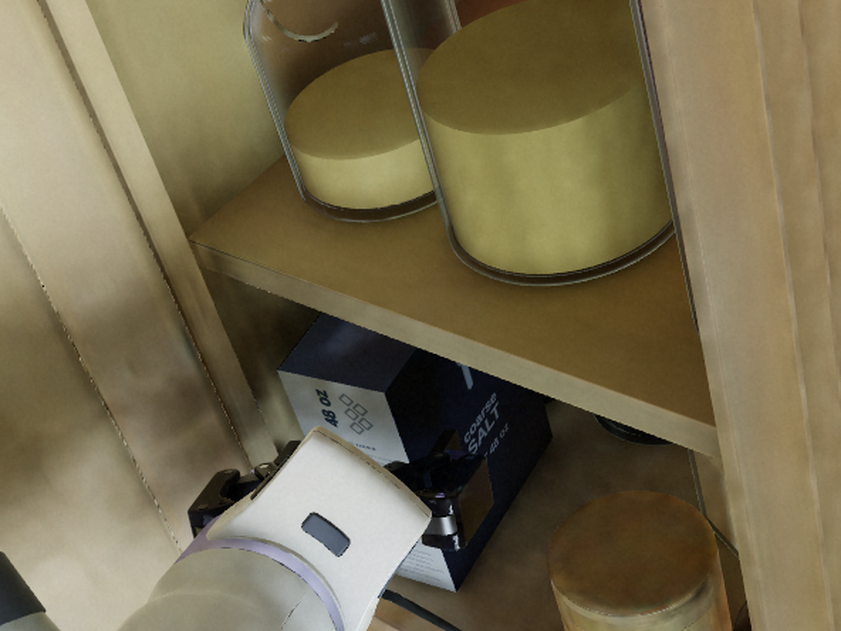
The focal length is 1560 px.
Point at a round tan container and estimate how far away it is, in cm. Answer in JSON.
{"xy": [625, 607], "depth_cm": 78.6}
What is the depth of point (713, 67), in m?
0.42
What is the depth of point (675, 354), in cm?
65.6
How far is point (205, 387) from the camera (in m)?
0.85
